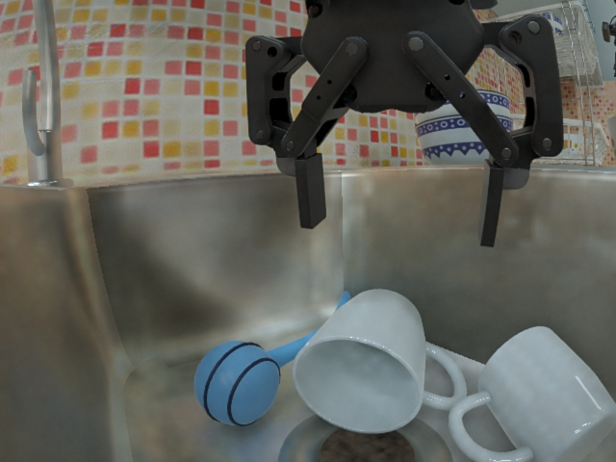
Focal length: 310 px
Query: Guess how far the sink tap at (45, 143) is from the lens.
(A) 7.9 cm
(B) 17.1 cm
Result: B
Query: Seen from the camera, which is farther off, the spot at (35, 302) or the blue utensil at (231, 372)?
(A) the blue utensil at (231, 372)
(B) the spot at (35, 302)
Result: A
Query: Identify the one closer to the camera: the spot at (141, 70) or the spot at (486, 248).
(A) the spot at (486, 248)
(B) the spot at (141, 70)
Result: A
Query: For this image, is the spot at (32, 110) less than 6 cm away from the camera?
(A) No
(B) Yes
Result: A
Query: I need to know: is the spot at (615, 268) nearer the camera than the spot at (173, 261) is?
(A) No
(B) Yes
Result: B
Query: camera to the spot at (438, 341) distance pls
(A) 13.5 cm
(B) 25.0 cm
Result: B
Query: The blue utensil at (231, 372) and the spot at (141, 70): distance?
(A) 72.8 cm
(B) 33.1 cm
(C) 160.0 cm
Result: B
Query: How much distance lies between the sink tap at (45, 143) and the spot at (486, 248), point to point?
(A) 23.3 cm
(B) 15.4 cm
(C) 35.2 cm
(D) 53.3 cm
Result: C
